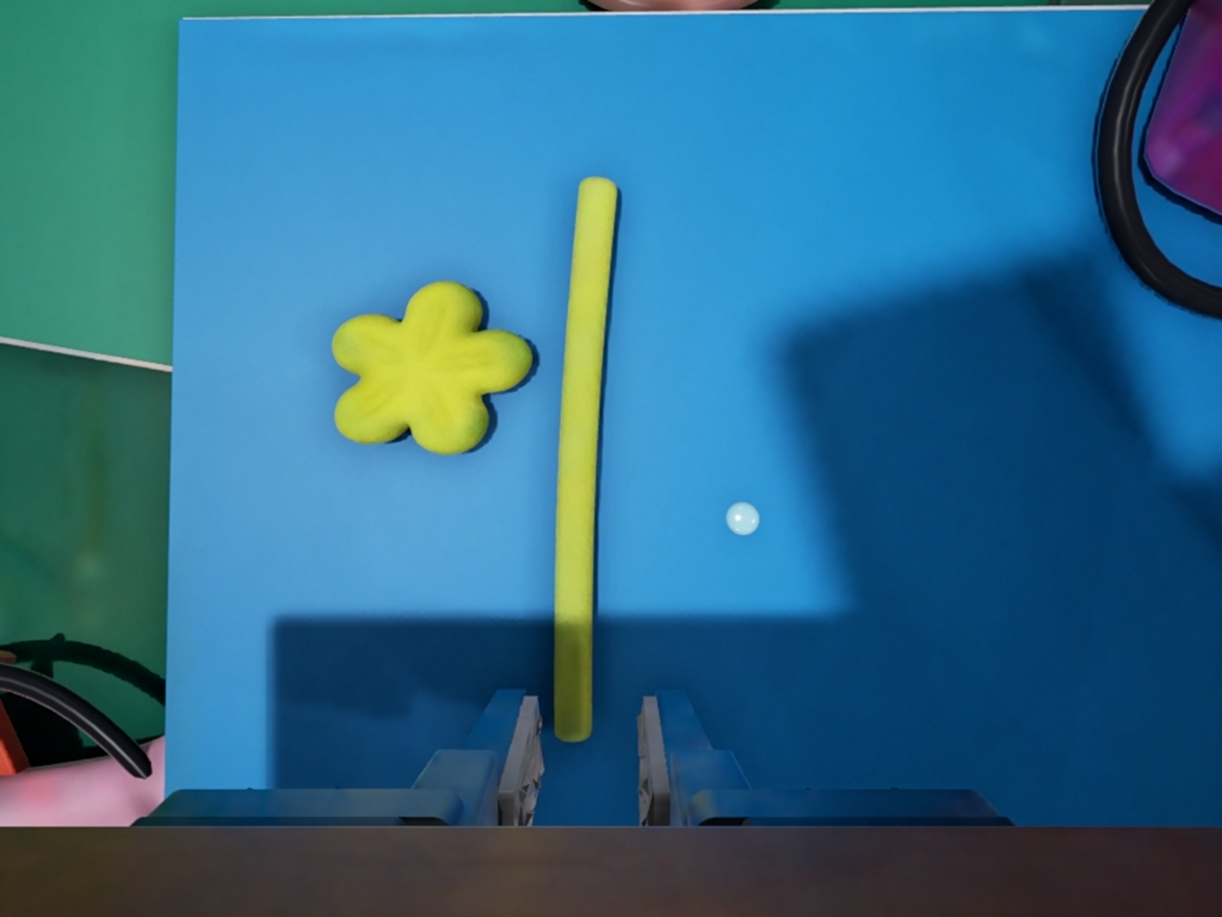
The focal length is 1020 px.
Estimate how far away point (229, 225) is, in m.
0.178
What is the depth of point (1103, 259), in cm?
18.0
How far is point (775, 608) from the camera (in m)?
0.181
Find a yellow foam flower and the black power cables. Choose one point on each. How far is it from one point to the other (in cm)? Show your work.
Yellow foam flower: pixel (442, 393), depth: about 17.0 cm
Black power cables: pixel (86, 722), depth: about 18.5 cm
Difference across the image: about 8.9 cm
Depth difference = 18.5 - 17.0 = 1.5 cm
Total distance = sqrt(difference across the image^2 + depth difference^2) = sqrt(8.9^2 + 1.5^2) = 9.0 cm
